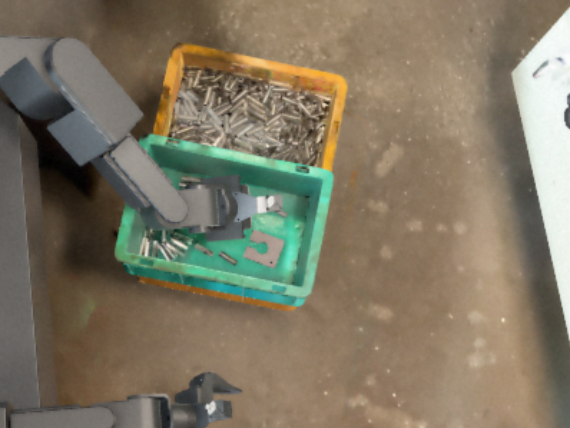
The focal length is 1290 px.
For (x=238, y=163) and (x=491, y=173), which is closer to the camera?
(x=238, y=163)

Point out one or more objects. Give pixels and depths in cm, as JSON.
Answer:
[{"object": "yellow plastic crate", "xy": [332, 86], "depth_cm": 221.9}, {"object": "slotted metal plate", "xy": [277, 245], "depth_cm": 214.4}]

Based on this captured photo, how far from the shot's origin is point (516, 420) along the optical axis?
2.301 metres

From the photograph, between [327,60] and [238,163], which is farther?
[327,60]

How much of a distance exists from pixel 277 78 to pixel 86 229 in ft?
1.442

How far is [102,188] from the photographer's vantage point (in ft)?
7.659

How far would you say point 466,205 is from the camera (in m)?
2.360

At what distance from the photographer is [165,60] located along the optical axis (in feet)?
7.801

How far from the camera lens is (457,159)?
7.785ft

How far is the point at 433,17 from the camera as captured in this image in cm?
241.5

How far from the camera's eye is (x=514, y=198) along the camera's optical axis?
2366 mm

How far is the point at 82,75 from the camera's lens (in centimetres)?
184.4

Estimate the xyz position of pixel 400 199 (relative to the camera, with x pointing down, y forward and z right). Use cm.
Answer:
(-2.6, 235.6, 21.1)

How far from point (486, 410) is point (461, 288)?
8.75 inches

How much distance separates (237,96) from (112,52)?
0.967 feet

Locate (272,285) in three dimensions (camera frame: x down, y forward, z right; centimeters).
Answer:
(11.2, 202.2, -1.9)

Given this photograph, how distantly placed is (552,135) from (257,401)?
71.5 cm

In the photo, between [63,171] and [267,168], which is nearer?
[267,168]
